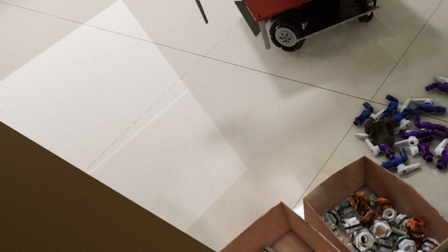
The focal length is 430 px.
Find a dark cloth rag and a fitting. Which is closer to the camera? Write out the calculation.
Dark cloth rag: pixel (379, 131), depth ≈ 127.5 cm
Fitting: pixel (360, 204), depth ≈ 108.5 cm
Comparison: 108.5 < 127.5
Closer to the camera: fitting
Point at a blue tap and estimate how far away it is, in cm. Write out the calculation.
Pixel: (402, 116)
Edge pixels: (397, 113), (407, 127)
Size in the image = √((407 - 397)² + (127 - 113)²) = 17 px
True size ≈ 5.1 cm
Distance from the camera = focal length × true size / size in the image = 430 × 5.1 / 17 = 129.0 cm
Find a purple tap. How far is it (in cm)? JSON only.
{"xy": [440, 86], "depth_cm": 134.1}
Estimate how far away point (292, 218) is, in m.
1.10
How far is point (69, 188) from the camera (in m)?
0.46
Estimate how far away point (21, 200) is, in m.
0.47
